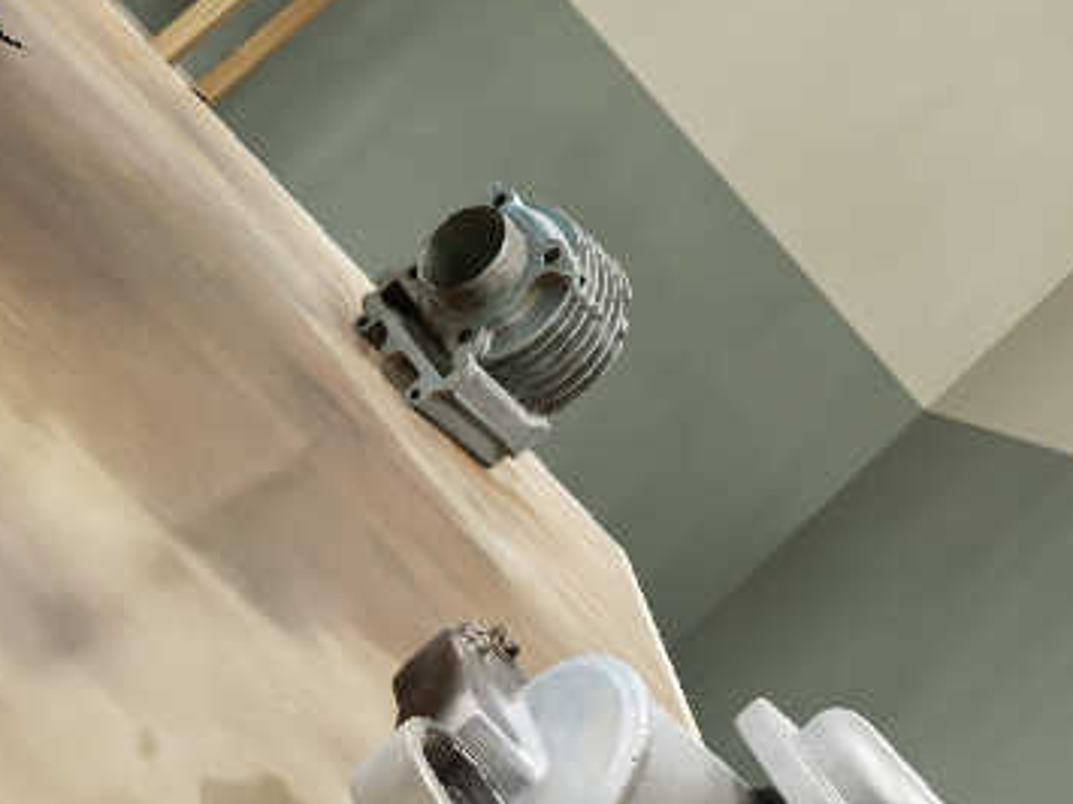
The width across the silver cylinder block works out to one hundred thirty-one millimetres.
